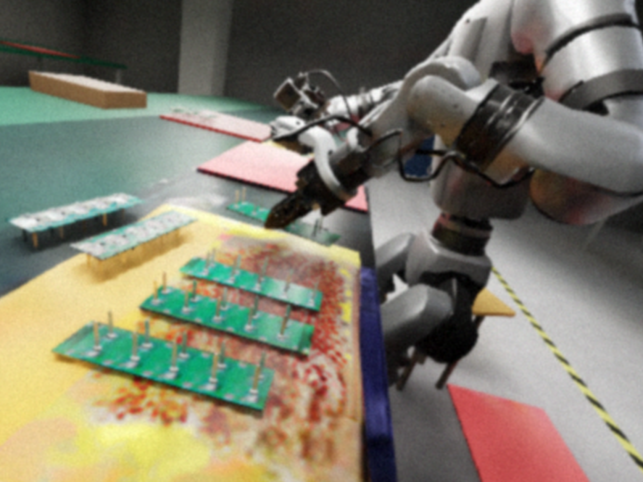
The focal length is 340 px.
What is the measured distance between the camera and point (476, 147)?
0.999 ft

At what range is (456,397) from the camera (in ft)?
4.425

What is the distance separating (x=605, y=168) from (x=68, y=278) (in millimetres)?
452

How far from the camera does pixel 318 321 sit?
1.121ft

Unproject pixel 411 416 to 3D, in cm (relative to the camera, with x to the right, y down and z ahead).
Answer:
(30.8, 63.2, 120.5)

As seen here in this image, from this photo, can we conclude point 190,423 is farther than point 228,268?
No

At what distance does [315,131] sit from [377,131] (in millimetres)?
78

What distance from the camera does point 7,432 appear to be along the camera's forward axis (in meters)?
0.158

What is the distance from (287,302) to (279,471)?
0.573ft

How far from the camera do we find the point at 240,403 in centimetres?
21.2

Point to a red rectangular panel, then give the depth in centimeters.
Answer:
(526, 461), 115.6 centimeters

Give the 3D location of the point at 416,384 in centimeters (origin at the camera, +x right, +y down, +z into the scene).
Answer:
(36.4, 58.2, 136.7)

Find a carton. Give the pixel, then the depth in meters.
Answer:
(84, 87), 1.125 meters

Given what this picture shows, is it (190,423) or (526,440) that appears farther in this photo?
(526,440)

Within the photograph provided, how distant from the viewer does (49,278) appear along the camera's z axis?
11.53 inches

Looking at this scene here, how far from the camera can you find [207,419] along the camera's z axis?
0.200 m

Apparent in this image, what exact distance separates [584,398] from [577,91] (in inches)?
70.26

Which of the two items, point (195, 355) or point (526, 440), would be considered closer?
point (195, 355)

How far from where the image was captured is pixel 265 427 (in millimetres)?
209

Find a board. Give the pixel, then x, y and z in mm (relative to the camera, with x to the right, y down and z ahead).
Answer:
(248,278), at (-84, 43, 368)
